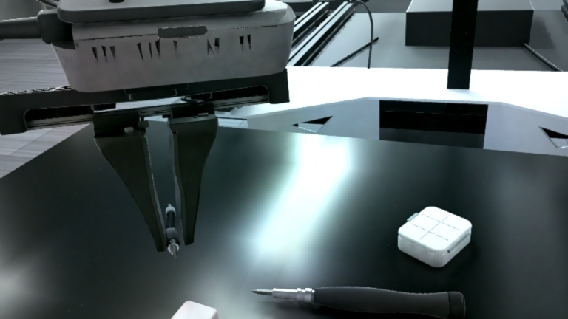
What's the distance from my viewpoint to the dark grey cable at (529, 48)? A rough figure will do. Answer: Roughly 35 inches from the viewpoint.
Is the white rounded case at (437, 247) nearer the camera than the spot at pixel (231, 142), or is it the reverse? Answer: The white rounded case at (437, 247) is closer to the camera.
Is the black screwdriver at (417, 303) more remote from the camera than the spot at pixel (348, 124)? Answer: no
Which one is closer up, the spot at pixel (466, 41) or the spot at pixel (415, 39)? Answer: The spot at pixel (466, 41) is the nearer one.
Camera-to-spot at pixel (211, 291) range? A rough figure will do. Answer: Looks like 15 inches.
